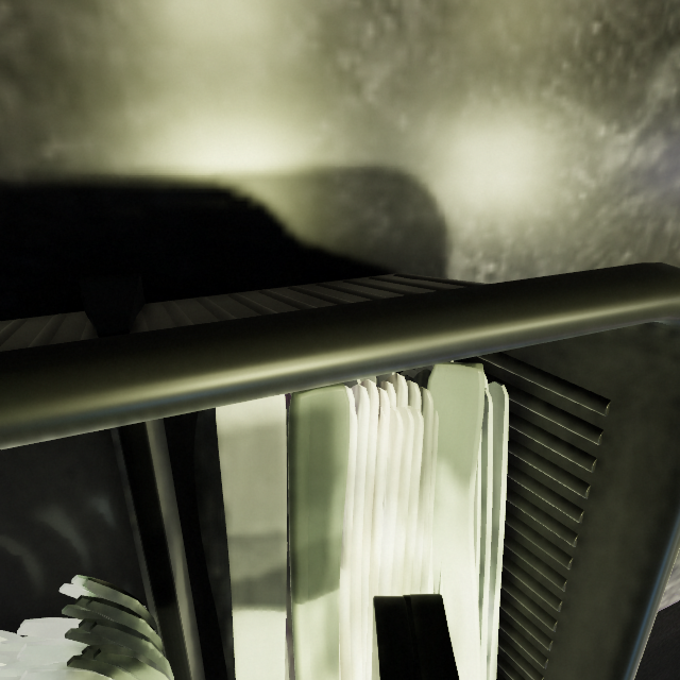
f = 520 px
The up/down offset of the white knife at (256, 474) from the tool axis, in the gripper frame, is 2.7cm up.
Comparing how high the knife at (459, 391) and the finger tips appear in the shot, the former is higher.
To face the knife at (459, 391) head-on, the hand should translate 1.4cm to the right and 3.5cm up.
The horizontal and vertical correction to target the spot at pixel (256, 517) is 2.7cm to the left and 1.8cm up.
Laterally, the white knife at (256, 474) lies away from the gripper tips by 2.6cm to the left.
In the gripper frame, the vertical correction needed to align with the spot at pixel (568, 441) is 2.3cm up.
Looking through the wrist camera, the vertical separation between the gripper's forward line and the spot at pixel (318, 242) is 6.3cm up.
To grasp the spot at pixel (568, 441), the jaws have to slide right.
